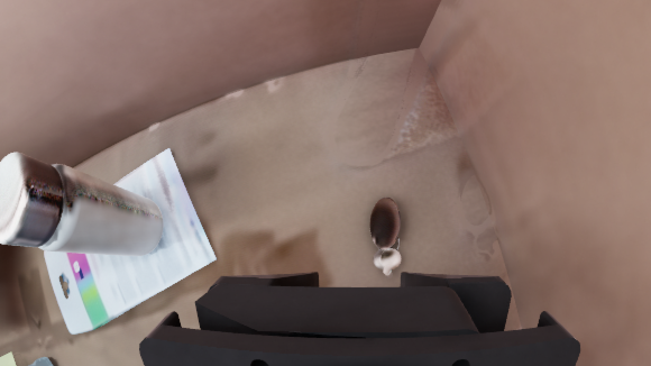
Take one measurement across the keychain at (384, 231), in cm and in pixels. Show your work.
Real span ≈ 7.5 cm
Edges: (384, 197), (384, 273)
Span in the image = 273 - 197 = 76 px
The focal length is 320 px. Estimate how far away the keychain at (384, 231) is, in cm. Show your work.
Depth = focal length × real span / span in the image = 320 × 7.5 / 76 = 31.6 cm
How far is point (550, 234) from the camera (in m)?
0.245
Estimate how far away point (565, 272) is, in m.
0.237
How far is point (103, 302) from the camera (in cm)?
28.2
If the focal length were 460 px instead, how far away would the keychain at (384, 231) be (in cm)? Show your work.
Depth = focal length × real span / span in the image = 460 × 7.5 / 76 = 45.4 cm
